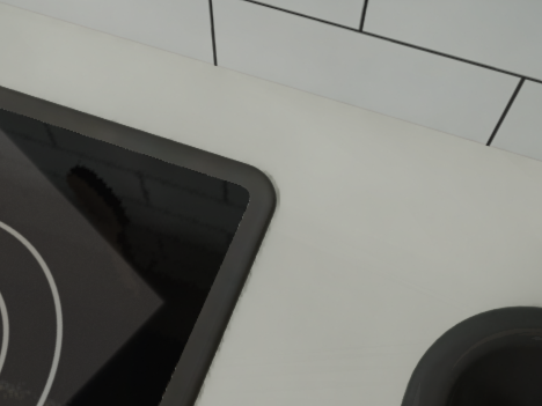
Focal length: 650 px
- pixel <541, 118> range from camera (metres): 0.200
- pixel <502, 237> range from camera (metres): 0.203
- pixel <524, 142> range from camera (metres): 0.212
